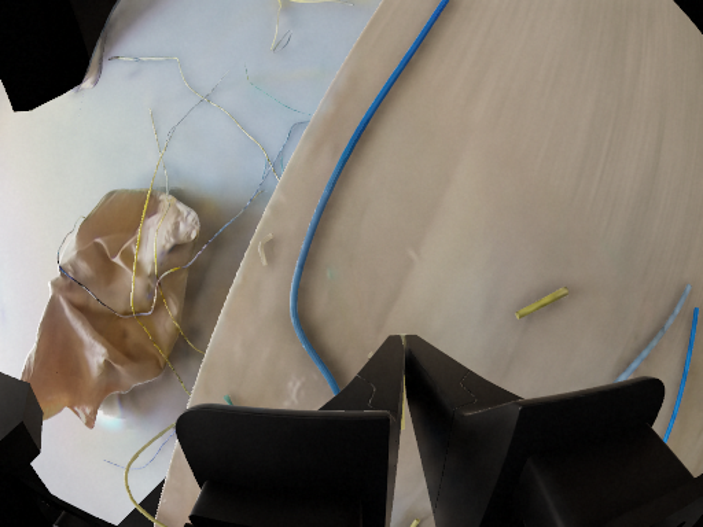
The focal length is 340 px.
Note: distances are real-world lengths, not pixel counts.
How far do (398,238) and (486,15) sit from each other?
132 mm

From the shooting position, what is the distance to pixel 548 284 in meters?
0.142

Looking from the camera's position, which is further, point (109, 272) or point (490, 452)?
point (109, 272)

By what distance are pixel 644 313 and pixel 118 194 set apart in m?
0.828

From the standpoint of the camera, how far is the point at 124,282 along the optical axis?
57.5 cm

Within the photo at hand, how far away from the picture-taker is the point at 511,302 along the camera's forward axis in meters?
0.144

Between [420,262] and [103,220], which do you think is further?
[103,220]

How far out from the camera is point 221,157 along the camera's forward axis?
64.1 cm

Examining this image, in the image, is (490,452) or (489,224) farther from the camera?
(489,224)

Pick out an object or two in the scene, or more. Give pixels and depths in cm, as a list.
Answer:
- pale blue wire offcut [644,352]: 13.4 cm
- yellow scrap [549,297]: 13.8 cm

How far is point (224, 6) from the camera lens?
2.071 ft

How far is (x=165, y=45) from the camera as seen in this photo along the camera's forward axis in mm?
648

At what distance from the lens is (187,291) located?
25.90 inches

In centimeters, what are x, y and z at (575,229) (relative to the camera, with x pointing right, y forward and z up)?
(10.8, 14.0, 1.6)

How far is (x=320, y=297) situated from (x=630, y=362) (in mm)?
173

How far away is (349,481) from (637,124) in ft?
0.707

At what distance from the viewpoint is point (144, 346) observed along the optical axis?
1.953 feet

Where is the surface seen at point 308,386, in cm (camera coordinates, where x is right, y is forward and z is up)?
(-2.0, 15.4, -5.8)
